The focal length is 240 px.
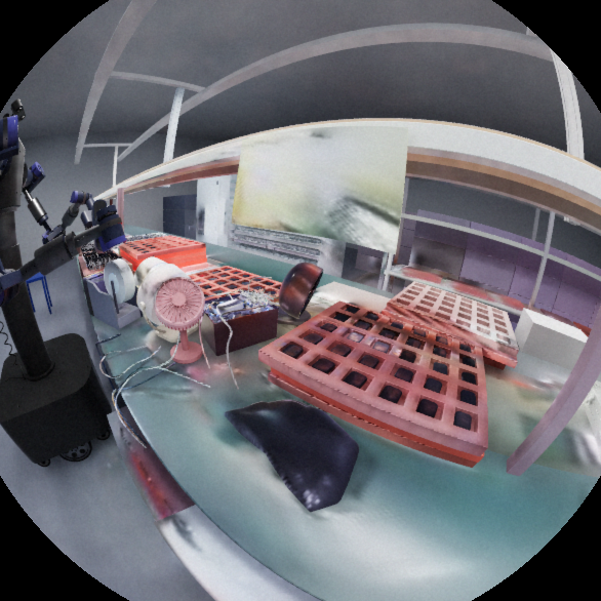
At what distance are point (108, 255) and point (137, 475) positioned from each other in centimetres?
94.4

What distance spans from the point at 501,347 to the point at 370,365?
42.0cm

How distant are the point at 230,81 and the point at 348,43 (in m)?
0.808

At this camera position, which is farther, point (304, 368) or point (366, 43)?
point (366, 43)

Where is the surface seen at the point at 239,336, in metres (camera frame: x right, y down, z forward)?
(-0.143, 0.086, 0.553)

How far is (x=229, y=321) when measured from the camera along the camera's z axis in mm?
518

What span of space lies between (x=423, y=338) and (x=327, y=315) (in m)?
0.258

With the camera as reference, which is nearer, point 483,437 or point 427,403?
point 483,437

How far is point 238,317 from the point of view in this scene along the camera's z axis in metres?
0.541

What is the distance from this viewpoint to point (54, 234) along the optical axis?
2.514 ft

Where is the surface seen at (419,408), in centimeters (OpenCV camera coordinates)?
(19.6, 17.9, 33.8)

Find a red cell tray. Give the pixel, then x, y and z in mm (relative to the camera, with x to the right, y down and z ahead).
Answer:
(407, 419), at (164, 184, 315)

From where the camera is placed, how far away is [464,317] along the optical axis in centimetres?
67.1

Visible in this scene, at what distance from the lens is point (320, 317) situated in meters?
0.623

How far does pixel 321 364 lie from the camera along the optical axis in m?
0.443

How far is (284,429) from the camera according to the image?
1.084 ft

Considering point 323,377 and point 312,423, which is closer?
point 312,423

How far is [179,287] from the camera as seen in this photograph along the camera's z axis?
466 mm

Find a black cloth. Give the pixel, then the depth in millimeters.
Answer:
(313,458), 284 millimeters
